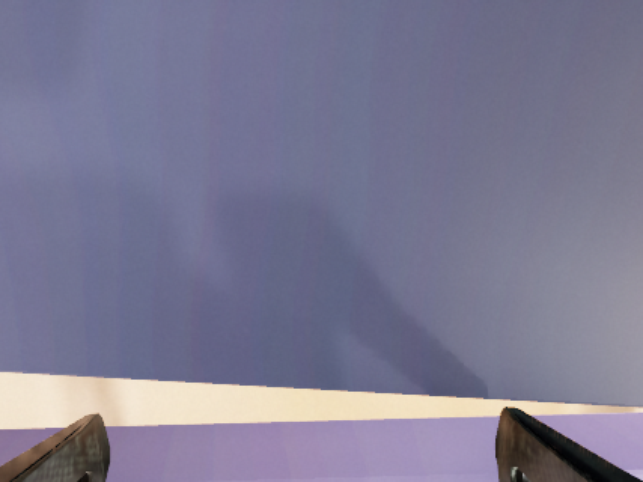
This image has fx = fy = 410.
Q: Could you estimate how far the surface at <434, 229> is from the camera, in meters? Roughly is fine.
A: 0.09 m from the camera.
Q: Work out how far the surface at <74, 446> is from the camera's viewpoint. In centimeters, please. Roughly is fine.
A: Its depth is about 8 cm.
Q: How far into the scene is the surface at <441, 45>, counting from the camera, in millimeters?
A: That's 87 mm.
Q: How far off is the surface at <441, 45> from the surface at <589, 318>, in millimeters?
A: Roughly 72 mm.
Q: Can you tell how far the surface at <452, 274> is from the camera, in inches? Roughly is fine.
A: Maybe 4 in.
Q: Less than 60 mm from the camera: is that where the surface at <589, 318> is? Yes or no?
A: No
